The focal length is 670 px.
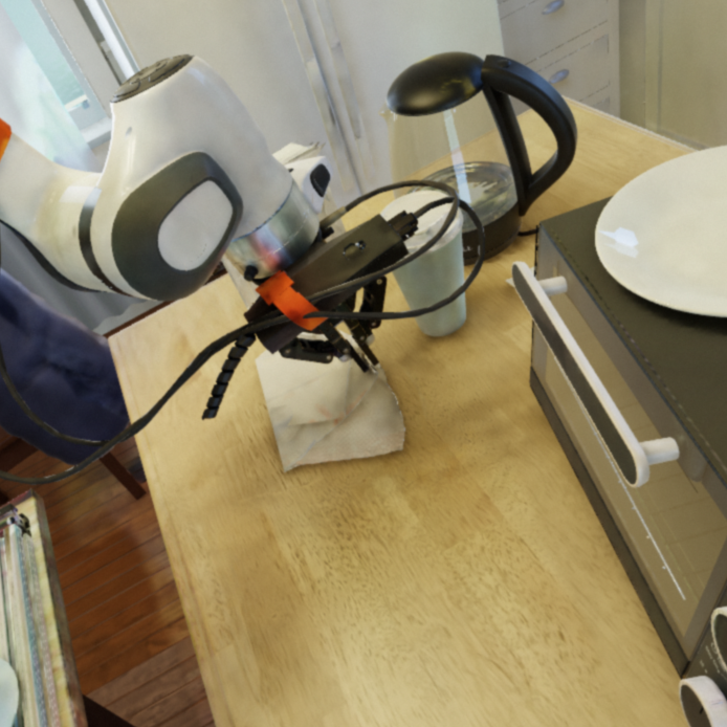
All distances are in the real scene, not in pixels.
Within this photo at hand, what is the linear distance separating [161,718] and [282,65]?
5.215 feet

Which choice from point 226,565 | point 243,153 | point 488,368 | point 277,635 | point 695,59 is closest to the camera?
point 243,153

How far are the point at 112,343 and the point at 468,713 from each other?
2.344ft

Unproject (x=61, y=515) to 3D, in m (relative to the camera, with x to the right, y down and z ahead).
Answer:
(-0.946, 0.476, 2.017)

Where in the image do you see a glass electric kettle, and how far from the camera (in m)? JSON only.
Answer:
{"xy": [430, 120], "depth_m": 0.738}

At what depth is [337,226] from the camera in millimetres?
885

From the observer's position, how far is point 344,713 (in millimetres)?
511

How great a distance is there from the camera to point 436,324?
2.499ft

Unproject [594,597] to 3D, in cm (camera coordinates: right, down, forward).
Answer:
(17.9, 18.3, 52.6)

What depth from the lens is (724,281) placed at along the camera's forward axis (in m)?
0.435

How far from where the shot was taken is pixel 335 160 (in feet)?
6.122

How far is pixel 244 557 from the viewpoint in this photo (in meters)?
0.638

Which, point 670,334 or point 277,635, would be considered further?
point 277,635

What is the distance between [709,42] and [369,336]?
5.741 feet

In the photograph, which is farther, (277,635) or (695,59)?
(695,59)

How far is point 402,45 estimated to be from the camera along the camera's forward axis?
1.799 m

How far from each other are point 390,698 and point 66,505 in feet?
5.963

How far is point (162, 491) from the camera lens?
72.9 cm
